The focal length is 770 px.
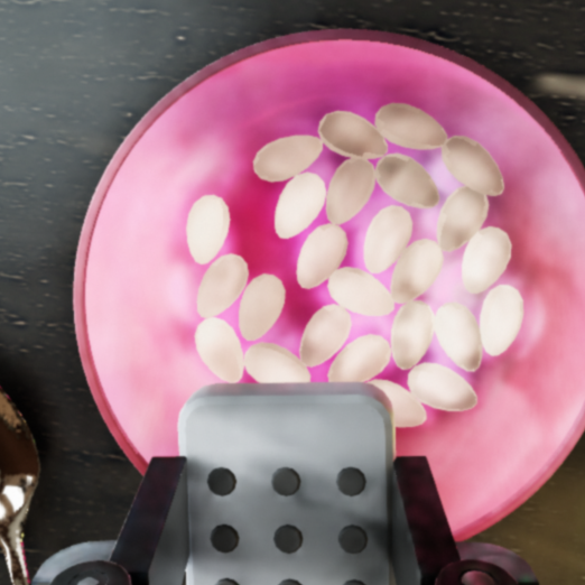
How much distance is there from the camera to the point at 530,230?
19.6 centimetres

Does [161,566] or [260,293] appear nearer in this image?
[161,566]

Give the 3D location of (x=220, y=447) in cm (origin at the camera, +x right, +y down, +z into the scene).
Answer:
(-1.4, 3.1, 15.7)

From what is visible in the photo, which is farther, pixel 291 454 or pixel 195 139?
pixel 195 139

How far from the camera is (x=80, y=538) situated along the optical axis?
23.4 cm

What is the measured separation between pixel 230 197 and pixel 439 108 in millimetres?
61

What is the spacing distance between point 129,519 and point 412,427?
98 mm

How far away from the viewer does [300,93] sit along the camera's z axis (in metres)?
0.19

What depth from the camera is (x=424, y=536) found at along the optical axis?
13.1 cm

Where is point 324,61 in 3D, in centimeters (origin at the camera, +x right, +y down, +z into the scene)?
(0.8, -5.5, 18.1)

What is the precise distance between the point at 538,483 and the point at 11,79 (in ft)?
0.56

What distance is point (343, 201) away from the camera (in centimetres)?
20.2

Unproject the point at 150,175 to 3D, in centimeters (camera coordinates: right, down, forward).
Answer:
(-3.5, -2.9, 19.2)

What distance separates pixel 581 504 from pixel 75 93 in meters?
0.18

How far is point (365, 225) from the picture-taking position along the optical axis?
8.24 inches

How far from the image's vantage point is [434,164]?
0.666 ft

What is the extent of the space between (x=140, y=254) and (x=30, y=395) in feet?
0.20

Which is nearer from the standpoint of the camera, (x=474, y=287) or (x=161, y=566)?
(x=161, y=566)

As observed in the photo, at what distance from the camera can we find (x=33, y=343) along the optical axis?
225 mm

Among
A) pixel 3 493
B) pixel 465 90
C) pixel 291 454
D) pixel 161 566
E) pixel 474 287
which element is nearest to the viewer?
pixel 161 566

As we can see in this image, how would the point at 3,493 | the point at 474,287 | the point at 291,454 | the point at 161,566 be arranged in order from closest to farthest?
the point at 161,566 < the point at 291,454 < the point at 474,287 < the point at 3,493

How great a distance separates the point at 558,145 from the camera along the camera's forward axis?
0.16 meters

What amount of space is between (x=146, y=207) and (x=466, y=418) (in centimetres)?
10.1
